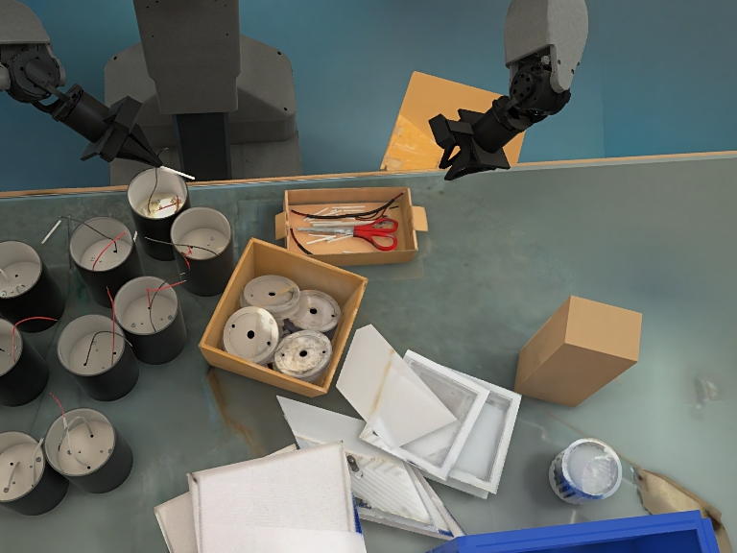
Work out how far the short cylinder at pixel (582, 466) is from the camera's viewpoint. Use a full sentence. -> In camera coordinates, the short cylinder at pixel (582, 466) has a depth of 124.3 cm.
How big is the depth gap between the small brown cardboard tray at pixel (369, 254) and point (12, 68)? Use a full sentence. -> The small brown cardboard tray at pixel (369, 254) is more remote from the camera than point (12, 68) by 29.4 cm.
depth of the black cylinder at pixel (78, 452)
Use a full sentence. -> Looking through the camera, the black cylinder at pixel (78, 452) is about 115.1 cm away.
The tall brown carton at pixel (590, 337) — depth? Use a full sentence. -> Judging by eye, the tall brown carton at pixel (590, 337) is 113.0 cm from the camera.
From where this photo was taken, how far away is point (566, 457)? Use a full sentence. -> Looking through the camera, point (566, 457) is about 123.0 cm away.
